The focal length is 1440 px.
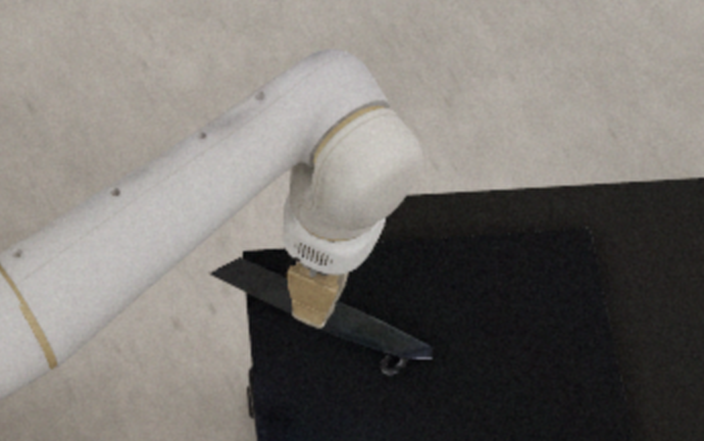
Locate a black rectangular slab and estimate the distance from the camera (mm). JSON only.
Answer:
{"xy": [539, 325], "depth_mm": 1429}

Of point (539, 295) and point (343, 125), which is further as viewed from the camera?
point (539, 295)

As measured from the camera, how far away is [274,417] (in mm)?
1364

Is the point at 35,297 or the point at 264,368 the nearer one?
the point at 35,297

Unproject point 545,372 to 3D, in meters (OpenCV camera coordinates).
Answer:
(0.190, 0.149, 1.406)

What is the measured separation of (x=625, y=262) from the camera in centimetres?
149.3

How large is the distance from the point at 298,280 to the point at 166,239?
0.805ft

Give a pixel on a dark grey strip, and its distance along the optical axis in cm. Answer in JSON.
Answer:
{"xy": [400, 346], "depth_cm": 138.2}

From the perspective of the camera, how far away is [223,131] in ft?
3.52

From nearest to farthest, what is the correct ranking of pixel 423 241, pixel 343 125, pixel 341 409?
pixel 343 125 < pixel 341 409 < pixel 423 241

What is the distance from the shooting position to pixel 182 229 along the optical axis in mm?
1039

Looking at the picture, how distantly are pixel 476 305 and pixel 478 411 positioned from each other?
11.2cm

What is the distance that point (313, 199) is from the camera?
3.706 feet

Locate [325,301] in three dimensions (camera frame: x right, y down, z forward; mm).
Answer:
(-23, 71, 1266)

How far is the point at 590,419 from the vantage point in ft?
4.55

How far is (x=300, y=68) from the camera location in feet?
3.59

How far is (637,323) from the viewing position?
4.793ft

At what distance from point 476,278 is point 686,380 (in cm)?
23.7

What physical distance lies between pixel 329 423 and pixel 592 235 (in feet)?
1.16
